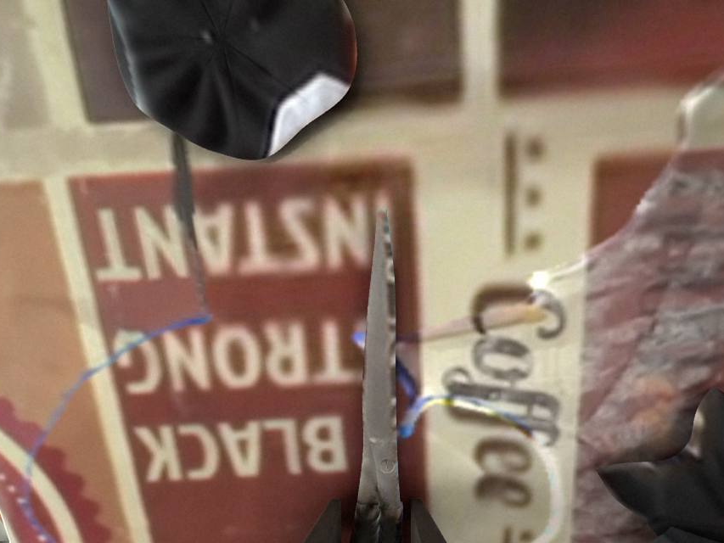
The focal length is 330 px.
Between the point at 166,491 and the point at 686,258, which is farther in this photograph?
the point at 166,491

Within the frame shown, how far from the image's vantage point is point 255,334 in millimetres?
99

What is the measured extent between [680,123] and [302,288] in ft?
0.36

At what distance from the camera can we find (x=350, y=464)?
10.6 cm

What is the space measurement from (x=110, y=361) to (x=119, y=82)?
0.254 ft

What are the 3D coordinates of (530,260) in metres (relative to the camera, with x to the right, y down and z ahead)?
(0.048, -0.003, 0.090)

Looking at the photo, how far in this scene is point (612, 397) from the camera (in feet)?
0.32

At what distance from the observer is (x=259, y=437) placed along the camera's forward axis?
0.11 m

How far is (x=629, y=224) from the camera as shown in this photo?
87mm

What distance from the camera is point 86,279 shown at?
0.10 m

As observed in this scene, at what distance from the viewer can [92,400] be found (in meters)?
0.11

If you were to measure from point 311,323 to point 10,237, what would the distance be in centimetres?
8.6

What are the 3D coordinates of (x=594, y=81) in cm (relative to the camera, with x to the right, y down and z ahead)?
(5.9, -4.9, 8.1)

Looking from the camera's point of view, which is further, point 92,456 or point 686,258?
point 92,456

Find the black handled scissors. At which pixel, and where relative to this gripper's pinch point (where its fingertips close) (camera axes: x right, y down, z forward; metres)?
(380, 387), offset (0.001, -0.047, -0.016)

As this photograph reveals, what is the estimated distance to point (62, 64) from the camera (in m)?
0.09

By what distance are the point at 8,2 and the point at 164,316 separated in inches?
3.34
